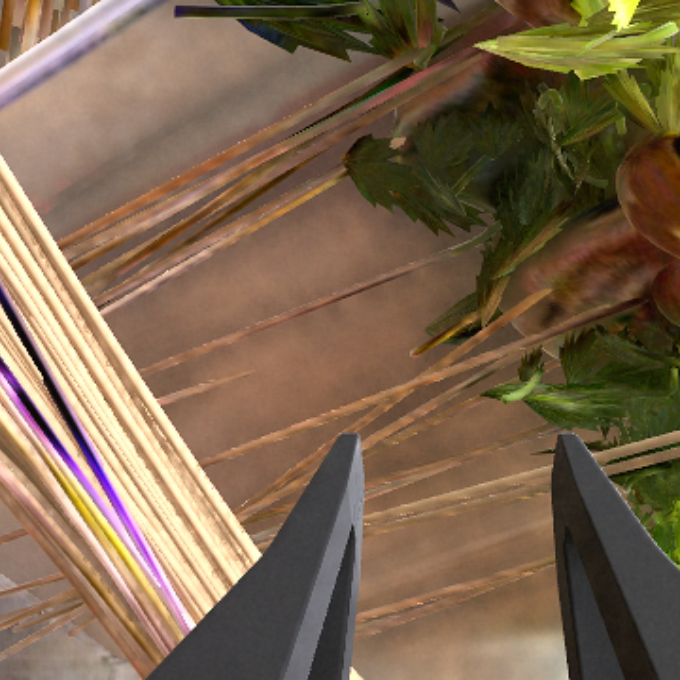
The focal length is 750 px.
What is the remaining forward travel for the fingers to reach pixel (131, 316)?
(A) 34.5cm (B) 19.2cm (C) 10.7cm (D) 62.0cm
(C) 10.7cm
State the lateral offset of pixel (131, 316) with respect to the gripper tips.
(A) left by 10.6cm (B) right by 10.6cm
(A) left by 10.6cm
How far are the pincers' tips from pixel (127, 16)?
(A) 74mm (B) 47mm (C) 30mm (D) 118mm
(D) 118mm
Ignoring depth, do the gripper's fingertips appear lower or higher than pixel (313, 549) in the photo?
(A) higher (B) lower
(A) higher
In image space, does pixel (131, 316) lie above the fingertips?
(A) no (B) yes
(B) yes
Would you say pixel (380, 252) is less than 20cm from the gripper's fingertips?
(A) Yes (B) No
(A) Yes
